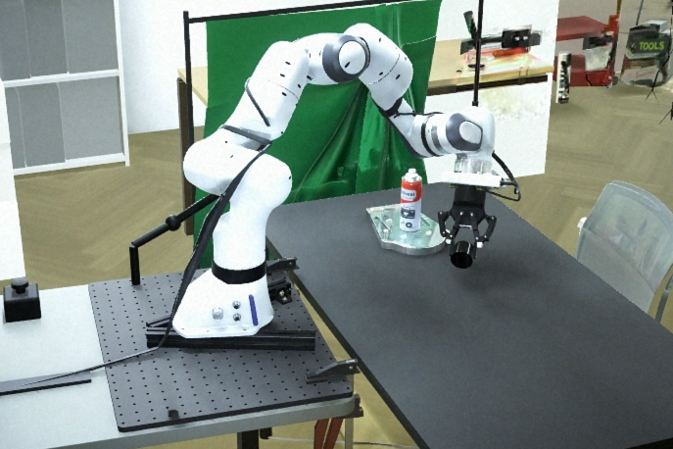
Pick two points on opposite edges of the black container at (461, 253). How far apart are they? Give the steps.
Actual span ~ 6.8 cm
Endpoints: (461, 240), (461, 268)
Span in pixels = 268 - 240 = 28 px
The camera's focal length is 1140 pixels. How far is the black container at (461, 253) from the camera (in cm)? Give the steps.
Depth = focal length * actual span / span in pixels = 1140 * 6.8 / 28 = 276.9 cm
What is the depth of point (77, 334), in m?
2.516
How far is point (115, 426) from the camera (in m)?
2.185
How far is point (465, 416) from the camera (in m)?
2.225
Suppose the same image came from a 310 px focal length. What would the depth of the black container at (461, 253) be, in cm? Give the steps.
Depth = focal length * actual span / span in pixels = 310 * 6.8 / 28 = 75.3 cm
